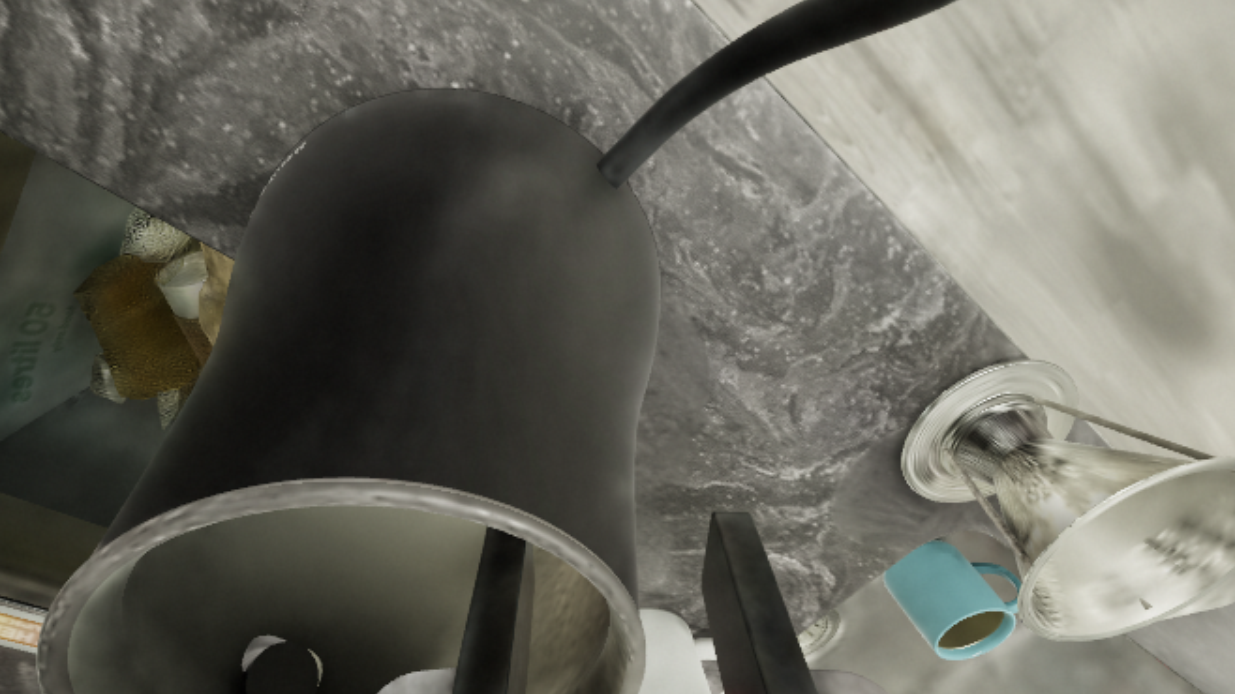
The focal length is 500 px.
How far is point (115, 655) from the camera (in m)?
0.070
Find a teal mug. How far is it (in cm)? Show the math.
Location: (933, 589)
Endpoints: (916, 627), (1000, 564)
Size in pixels = sqrt((1000 - 916)**2 + (627 - 564)**2) = 105 px
True size ~ 10.9 cm
Distance from the camera = focal length * true size / size in pixels = 500 * 10.9 / 105 = 51.9 cm
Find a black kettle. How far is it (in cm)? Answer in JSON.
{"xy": [455, 357], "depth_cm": 7.6}
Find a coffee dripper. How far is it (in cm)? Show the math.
Location: (1145, 561)
Endpoints: (1025, 626), (1119, 424)
Size in pixels = sqrt((1119 - 1025)**2 + (626 - 424)**2) = 223 px
True size ~ 10.3 cm
Distance from the camera = focal length * true size / size in pixels = 500 * 10.3 / 223 = 23.1 cm
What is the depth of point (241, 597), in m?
0.106
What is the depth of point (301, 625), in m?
0.113
